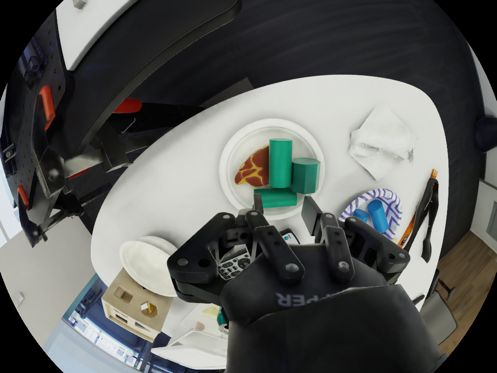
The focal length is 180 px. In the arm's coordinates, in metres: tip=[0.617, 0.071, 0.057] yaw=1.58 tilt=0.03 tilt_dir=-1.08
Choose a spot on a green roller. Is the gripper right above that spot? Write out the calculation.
Green roller: pixel (278, 177)
Spot straight below the gripper: (275, 181)
Offset right in the image: about 0.002 m
Offset up in the image: about 0.006 m
Image right, in the arm's axes = (cos(yaw), sin(yaw)) = (cos(1.58), sin(1.58)) = (-0.009, 1.000)
Image up, in the arm's axes = (-sin(yaw), cos(yaw)) = (-1.000, -0.009)
Move = offset right * image right + offset up * image up = 0.002 * (-0.009, 1.000) + 0.006 * (-1.000, -0.009) = (-0.006, 0.002) m
New position = tip + move = (0.617, 0.071) + (-0.006, 0.002) = (0.611, 0.073) m
Length of the move = sqrt((-0.006)^2 + 0.002^2) = 0.006 m
Lined up (within 0.02 m)? 0.006 < 0.02, so yes
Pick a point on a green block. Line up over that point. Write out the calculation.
Green block: pixel (307, 171)
Spot straight below the gripper: (275, 181)
Offset right in the image: about 0.038 m
Offset up in the image: about 0.017 m
Image right, in the arm's axes = (cos(yaw), sin(yaw)) = (cos(1.58), sin(1.58)) = (-0.009, 1.000)
Image up, in the arm's axes = (-sin(yaw), cos(yaw)) = (-1.000, -0.009)
Move = offset right * image right + offset up * image up = 0.038 * (-0.009, 1.000) + 0.017 * (-1.000, -0.009) = (-0.017, 0.038) m
New position = tip + move = (0.617, 0.071) + (-0.017, 0.038) = (0.600, 0.109) m
Length of the move = sqrt((-0.017)^2 + 0.038^2) = 0.042 m
Already lined up (within 0.02 m)? 0.042 >= 0.02, so no
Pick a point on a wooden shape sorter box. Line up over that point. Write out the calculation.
Wooden shape sorter box: pixel (124, 289)
Spot straight below the gripper: (275, 181)
Offset right in the image: about -0.283 m
Offset up in the image: about -0.245 m
Image right, in the arm's axes = (cos(yaw), sin(yaw)) = (cos(1.58), sin(1.58)) = (-0.009, 1.000)
Image up, in the arm's axes = (-sin(yaw), cos(yaw)) = (-1.000, -0.009)
Move = offset right * image right + offset up * image up = -0.283 * (-0.009, 1.000) + (-0.245) * (-1.000, -0.009) = (0.248, -0.281) m
New position = tip + move = (0.617, 0.071) + (0.248, -0.281) = (0.865, -0.210) m
Length of the move = sqrt(0.248^2 + (-0.281)^2) = 0.375 m
Already lined up (within 0.02 m)? 0.375 >= 0.02, so no
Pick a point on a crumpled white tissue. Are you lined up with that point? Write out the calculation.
Crumpled white tissue: pixel (396, 139)
Spot straight below the gripper: (275, 181)
Offset right in the image: about 0.186 m
Offset up in the image: about 0.078 m
Image right, in the arm's axes = (cos(yaw), sin(yaw)) = (cos(1.58), sin(1.58)) = (-0.009, 1.000)
Image up, in the arm's axes = (-sin(yaw), cos(yaw)) = (-1.000, -0.009)
Move = offset right * image right + offset up * image up = 0.186 * (-0.009, 1.000) + 0.078 * (-1.000, -0.009) = (-0.080, 0.185) m
New position = tip + move = (0.617, 0.071) + (-0.080, 0.185) = (0.537, 0.256) m
Length of the move = sqrt((-0.080)^2 + 0.185^2) = 0.202 m
Lined up (within 0.02 m)? 0.202 >= 0.02, so no
